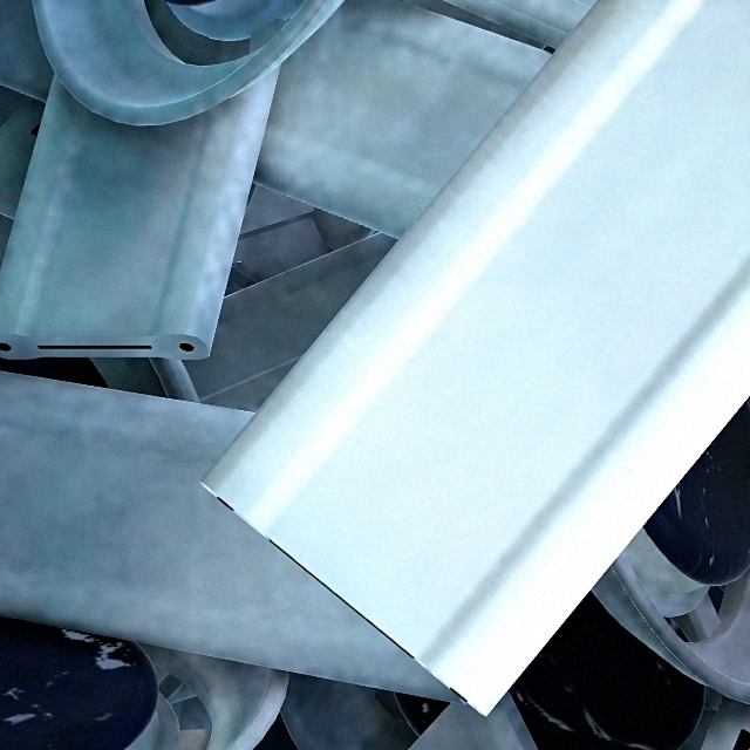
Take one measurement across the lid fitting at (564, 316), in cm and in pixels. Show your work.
Real size ≈ 5.3 cm
Edges: (427, 204), (713, 438)
Size in pixels = sqrt((713 - 427)^2 + (438 - 204)^2) = 370 px
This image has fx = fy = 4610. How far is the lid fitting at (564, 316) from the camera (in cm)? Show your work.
Distance from the camera = focal length * real size / size in pixels = 4610 * 5.3 / 370 = 66.0 cm
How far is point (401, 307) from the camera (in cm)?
65.7
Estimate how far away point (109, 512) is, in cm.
99.4
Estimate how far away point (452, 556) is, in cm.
65.2
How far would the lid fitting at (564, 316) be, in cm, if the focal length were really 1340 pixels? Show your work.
Distance from the camera = focal length * real size / size in pixels = 1340 * 5.3 / 370 = 19.2 cm
